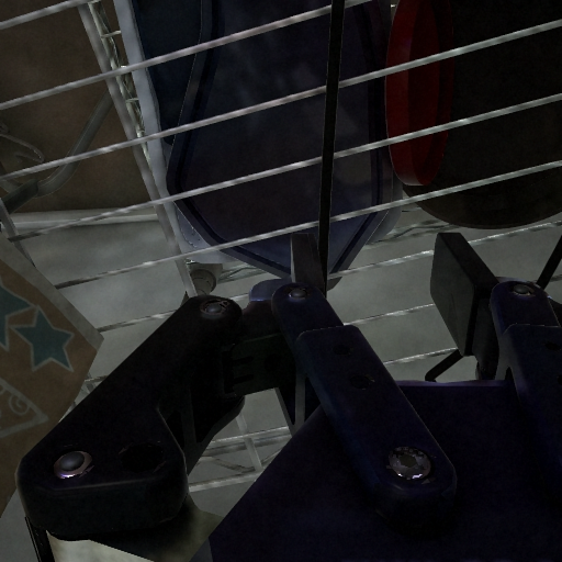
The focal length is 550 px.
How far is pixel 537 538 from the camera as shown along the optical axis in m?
0.071

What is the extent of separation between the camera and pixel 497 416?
0.091 metres

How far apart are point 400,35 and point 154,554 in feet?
1.254

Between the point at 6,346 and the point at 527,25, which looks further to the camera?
the point at 527,25

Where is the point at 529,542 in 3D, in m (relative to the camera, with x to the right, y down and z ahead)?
(0.032, 0.034, 0.070)

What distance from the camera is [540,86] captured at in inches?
20.40

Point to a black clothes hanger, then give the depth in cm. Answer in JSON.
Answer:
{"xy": [326, 208], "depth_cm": 25.9}

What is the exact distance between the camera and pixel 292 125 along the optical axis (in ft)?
1.363

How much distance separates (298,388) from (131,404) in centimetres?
3.4

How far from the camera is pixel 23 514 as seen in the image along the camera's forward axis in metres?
0.504

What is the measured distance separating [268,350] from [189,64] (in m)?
0.363

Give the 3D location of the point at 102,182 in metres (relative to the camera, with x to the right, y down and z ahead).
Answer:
(-0.416, -0.229, 1.274)

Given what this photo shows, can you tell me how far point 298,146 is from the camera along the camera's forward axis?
0.422 m

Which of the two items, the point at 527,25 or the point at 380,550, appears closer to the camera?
the point at 380,550

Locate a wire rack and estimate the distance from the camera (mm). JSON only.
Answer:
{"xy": [204, 278], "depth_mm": 597}

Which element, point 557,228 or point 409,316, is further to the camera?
point 557,228

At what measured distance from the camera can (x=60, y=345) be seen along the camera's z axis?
24.5cm

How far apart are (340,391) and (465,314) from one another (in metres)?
0.066

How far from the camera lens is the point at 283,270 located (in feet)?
1.569
